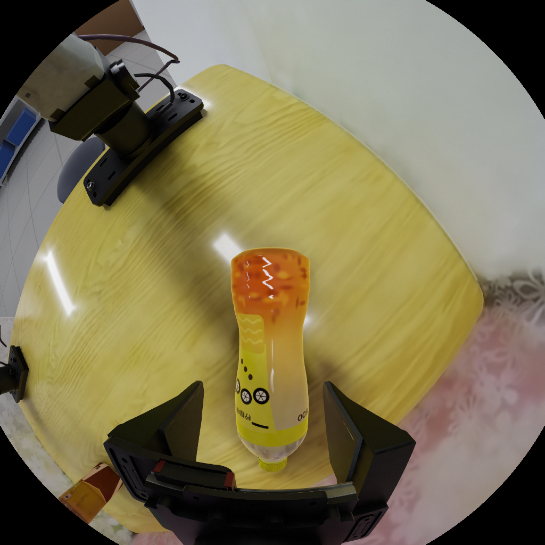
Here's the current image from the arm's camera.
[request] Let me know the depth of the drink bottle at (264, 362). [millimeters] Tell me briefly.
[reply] About 151 mm.
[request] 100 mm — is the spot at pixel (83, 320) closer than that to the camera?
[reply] no
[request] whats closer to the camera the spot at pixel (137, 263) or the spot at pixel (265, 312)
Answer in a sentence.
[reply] The spot at pixel (265, 312) is closer.
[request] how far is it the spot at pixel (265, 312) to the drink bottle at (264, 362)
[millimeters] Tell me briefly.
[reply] 39 mm or so.
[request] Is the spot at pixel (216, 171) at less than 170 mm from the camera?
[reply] no
